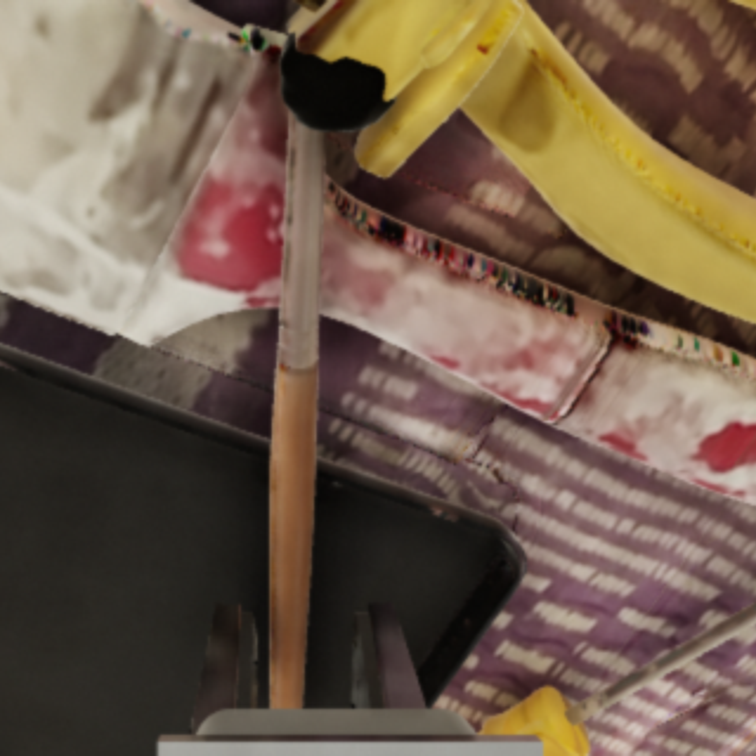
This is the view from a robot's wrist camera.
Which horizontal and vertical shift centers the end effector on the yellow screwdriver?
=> 4.6 centimetres right / 2.2 centimetres down
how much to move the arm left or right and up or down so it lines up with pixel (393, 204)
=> 1.3 centimetres right / 7.6 centimetres up
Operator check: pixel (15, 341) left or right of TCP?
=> left
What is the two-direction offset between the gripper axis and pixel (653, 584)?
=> 6.5 centimetres right / 0.3 centimetres up
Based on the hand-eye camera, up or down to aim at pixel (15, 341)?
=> up
